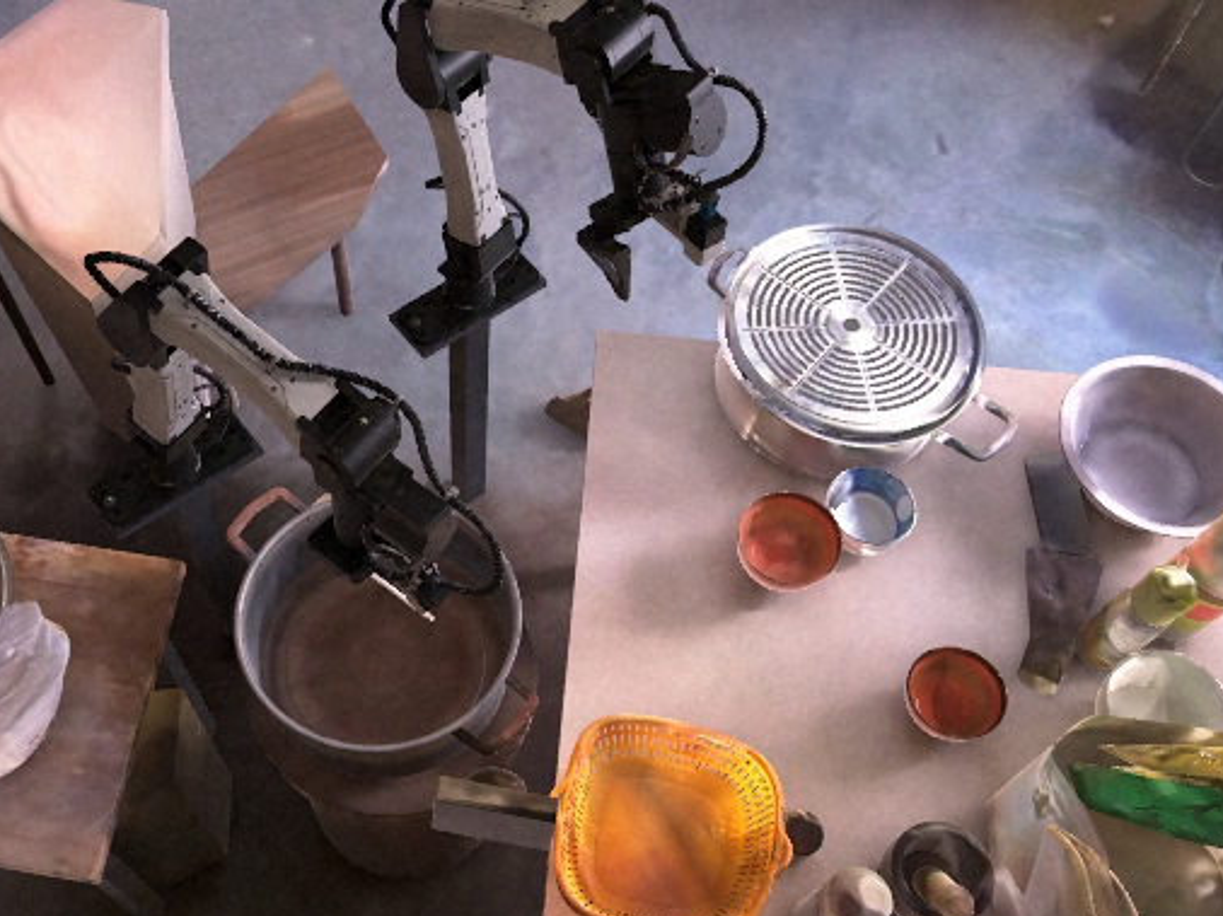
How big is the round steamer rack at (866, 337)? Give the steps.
True size ≈ 29.6 cm
Edge pixels: (734, 328), (969, 328)
Apparent size = 969 - 734 = 235 px
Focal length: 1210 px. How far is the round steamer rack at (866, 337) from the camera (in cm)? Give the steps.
Depth = focal length · true size / apparent size = 1210 · 29.6 / 235 = 152.4 cm
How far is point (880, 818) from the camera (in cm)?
135.1
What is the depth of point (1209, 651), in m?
1.45
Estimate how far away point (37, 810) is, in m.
1.35
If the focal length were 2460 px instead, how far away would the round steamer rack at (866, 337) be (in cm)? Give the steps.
Depth = focal length · true size / apparent size = 2460 · 29.6 / 235 = 309.9 cm
